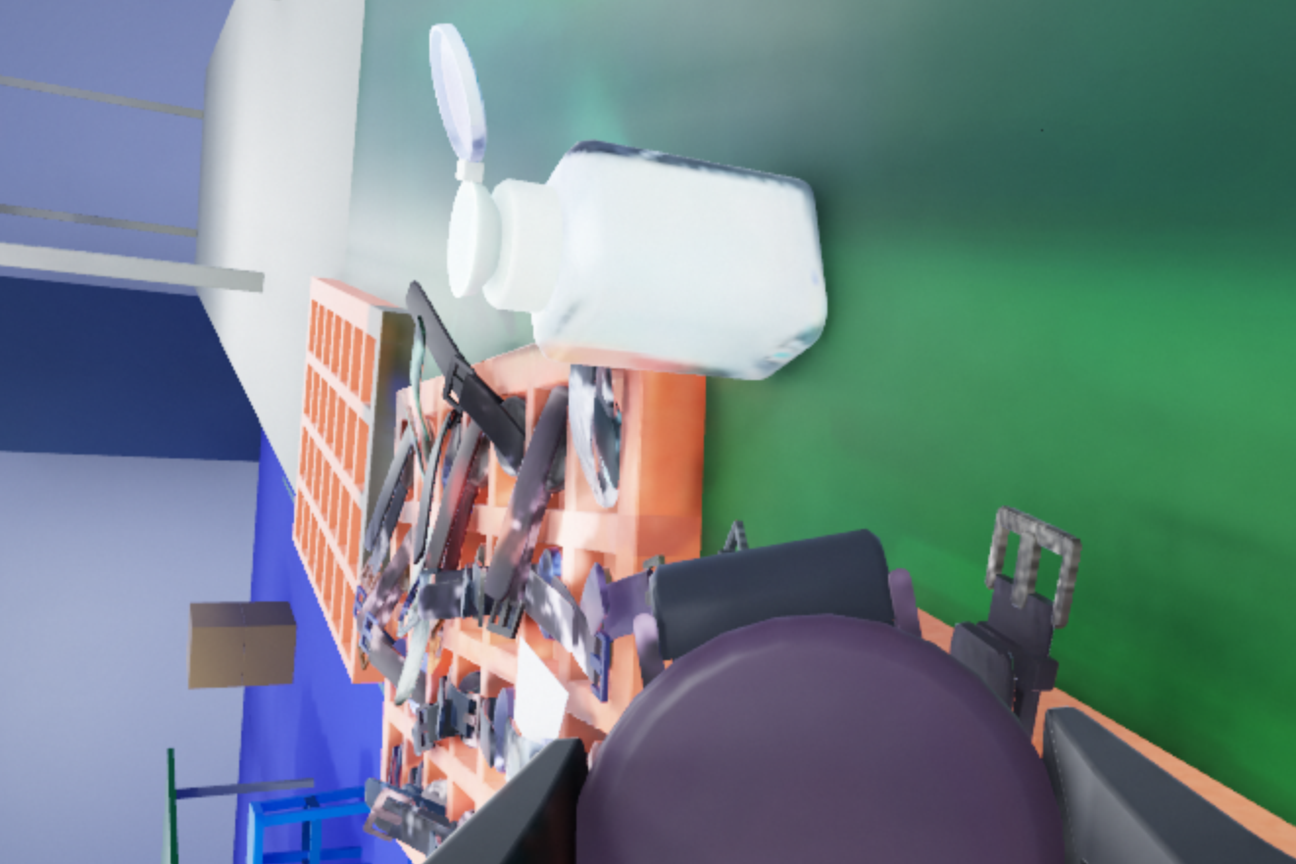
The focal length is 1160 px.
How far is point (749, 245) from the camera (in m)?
0.38
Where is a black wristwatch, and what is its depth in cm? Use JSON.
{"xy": [1028, 627], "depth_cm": 23.9}
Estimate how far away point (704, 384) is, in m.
0.47
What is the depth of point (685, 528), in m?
0.47
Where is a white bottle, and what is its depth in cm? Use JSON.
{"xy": [628, 238], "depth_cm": 35.7}
